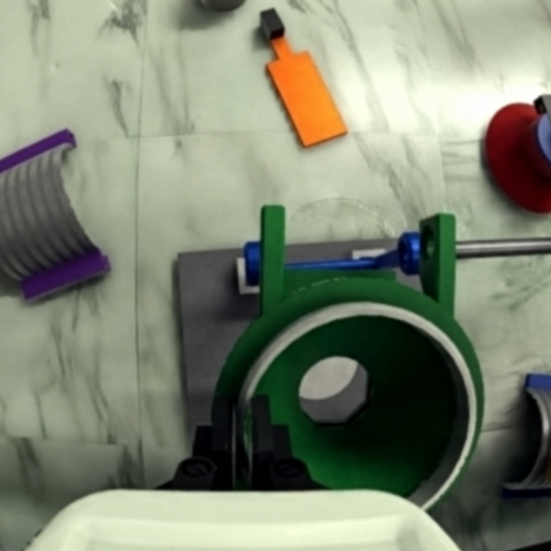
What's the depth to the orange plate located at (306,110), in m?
approx. 0.432 metres
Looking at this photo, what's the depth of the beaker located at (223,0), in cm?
approx. 41.6 centimetres
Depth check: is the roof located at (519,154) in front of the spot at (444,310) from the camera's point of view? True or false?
false
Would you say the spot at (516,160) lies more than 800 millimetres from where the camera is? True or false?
false
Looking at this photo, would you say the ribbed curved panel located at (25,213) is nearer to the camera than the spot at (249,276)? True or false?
false
